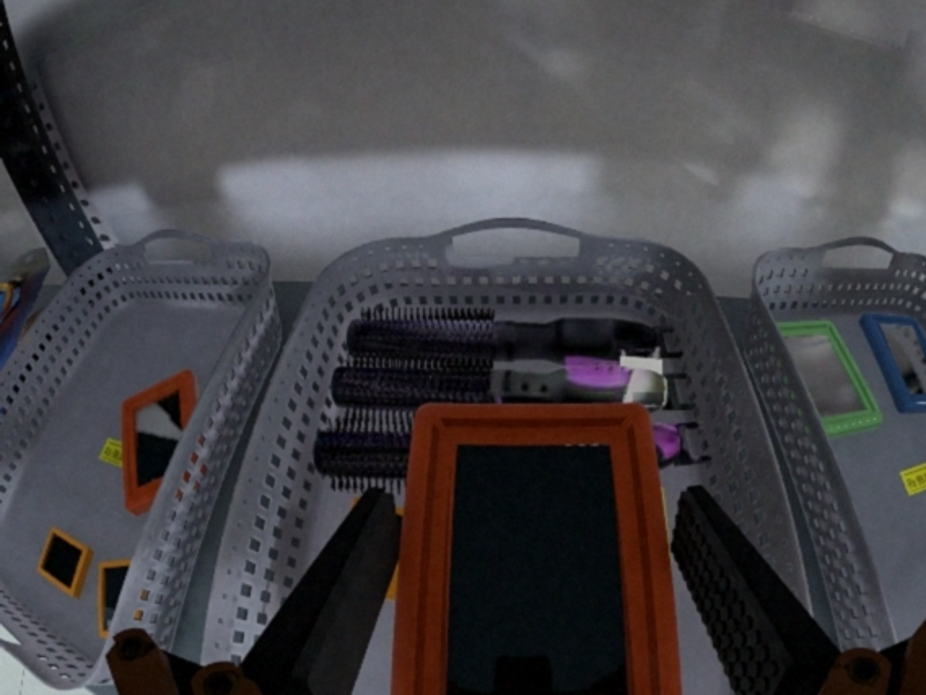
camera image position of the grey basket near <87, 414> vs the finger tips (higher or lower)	higher
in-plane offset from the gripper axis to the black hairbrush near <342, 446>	left: 10.4 cm; down: 3.8 cm
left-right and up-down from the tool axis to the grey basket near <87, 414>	left: 38.6 cm; down: 5.6 cm
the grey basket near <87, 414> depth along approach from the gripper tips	14.3 cm
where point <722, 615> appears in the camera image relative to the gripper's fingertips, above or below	below
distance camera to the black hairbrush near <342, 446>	24.2 cm
